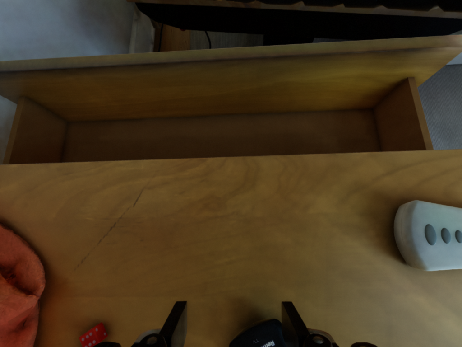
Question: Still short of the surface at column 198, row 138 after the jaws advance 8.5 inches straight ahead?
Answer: yes

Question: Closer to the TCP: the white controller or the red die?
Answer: the red die

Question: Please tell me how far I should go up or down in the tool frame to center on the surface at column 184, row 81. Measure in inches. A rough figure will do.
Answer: up: 11 inches

